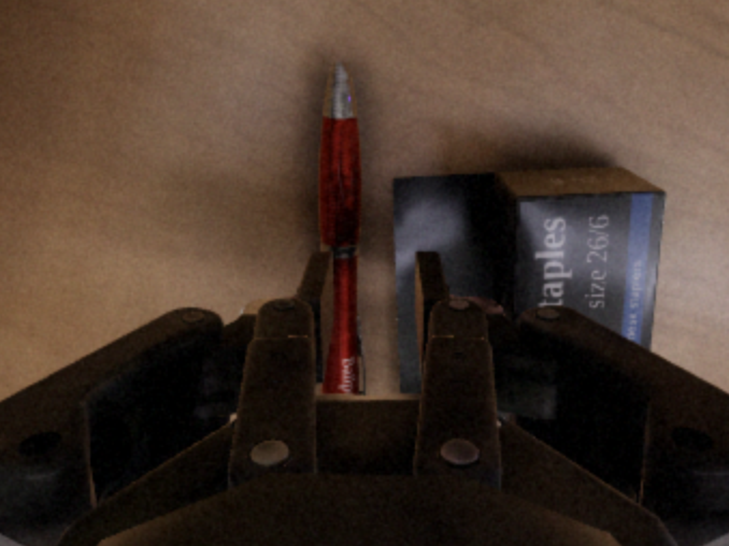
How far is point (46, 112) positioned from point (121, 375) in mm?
109

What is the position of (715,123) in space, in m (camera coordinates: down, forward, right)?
(-0.045, 0.197, 0.106)

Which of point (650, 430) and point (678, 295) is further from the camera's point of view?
point (678, 295)

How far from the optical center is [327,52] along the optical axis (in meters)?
0.189

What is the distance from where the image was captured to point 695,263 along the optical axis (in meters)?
0.213

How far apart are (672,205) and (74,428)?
0.179m

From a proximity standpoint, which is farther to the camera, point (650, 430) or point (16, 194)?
point (16, 194)

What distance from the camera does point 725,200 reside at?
0.674 ft

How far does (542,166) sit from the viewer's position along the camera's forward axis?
20.1cm

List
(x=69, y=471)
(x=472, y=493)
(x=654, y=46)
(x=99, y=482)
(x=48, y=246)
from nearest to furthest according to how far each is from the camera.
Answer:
(x=472, y=493) < (x=69, y=471) < (x=99, y=482) < (x=654, y=46) < (x=48, y=246)

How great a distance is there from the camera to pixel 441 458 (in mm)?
91

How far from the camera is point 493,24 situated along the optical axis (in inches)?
7.33

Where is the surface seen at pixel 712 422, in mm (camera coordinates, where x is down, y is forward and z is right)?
(23, 104, 54)

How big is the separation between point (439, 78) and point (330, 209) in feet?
0.164

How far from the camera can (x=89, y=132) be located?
0.198 m

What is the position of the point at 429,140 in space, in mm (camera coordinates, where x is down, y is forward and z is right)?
(-40, 199, 20)

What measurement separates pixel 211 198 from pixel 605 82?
12.3cm

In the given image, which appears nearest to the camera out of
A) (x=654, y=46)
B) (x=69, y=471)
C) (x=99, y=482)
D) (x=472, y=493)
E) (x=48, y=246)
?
(x=472, y=493)

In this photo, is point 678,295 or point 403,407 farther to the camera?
point 678,295

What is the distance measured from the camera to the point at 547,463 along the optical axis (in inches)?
3.97

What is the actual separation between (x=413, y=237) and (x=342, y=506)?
15.5 centimetres

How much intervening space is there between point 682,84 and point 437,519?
181 millimetres

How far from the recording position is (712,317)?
220 millimetres
